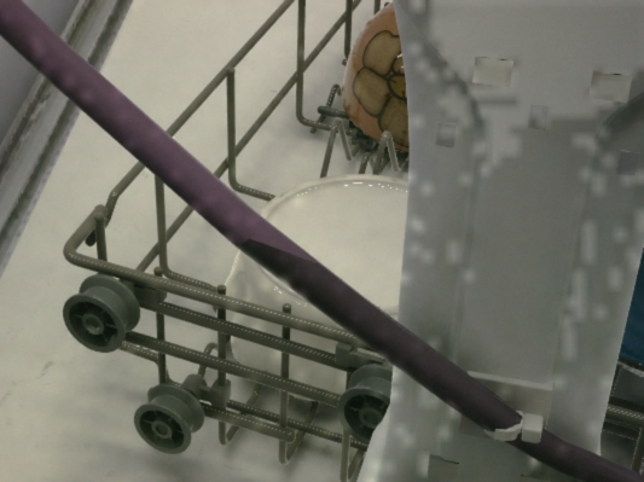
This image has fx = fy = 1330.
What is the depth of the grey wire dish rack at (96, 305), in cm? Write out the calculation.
Actual size ≈ 15.8 cm
Edges: (67, 241), (355, 472)
Apparent size = √((355 - 67)² + (472 - 241)²) = 369 px
Distance = focal length · actual size / apparent size = 1330 · 15.8 / 369 = 56.9 cm
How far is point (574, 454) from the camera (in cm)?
28.0
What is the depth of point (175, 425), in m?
0.566
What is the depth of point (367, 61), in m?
0.778
